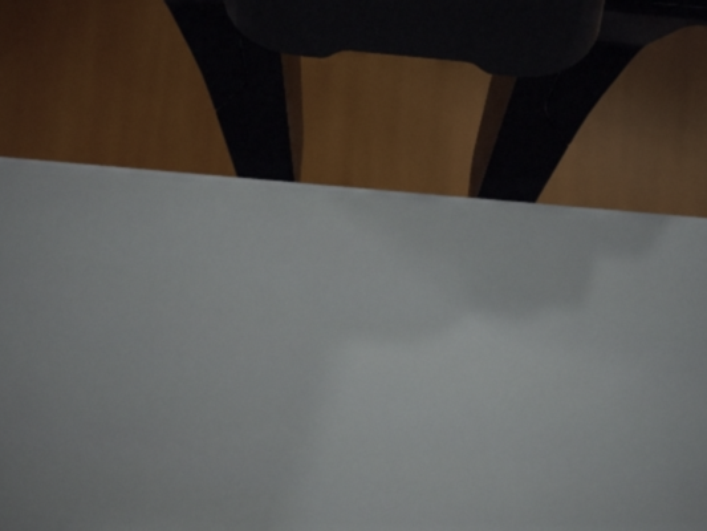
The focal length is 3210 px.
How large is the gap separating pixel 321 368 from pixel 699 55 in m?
0.967

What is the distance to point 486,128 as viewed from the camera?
1.635 feet

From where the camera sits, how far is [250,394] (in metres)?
0.408

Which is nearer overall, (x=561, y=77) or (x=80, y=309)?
(x=80, y=309)

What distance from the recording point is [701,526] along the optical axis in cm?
40.5

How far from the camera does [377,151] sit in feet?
4.407

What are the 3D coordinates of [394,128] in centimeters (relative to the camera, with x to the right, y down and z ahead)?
(1.7, -5.8, 134.7)

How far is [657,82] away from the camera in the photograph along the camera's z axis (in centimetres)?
135.6

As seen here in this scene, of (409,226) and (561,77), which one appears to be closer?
(409,226)

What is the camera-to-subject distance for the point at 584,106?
1.561 feet

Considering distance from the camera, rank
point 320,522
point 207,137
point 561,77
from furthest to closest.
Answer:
point 207,137 → point 561,77 → point 320,522

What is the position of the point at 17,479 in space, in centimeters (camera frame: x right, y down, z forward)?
(-4.2, 2.7, 40.4)

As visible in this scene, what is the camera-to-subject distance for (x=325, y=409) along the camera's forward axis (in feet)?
1.339

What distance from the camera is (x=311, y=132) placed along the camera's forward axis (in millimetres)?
1345

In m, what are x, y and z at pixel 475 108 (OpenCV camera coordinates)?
(0.051, -0.066, 1.350)

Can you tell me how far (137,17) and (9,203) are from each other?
949 millimetres

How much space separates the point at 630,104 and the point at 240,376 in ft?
3.136

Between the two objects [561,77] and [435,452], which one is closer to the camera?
[435,452]

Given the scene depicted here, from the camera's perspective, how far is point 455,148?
4.412 feet

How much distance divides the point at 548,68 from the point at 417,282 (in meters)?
0.034

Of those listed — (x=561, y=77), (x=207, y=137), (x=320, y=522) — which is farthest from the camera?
(x=207, y=137)

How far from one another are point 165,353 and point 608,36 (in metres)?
0.091

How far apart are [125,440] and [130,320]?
16 millimetres
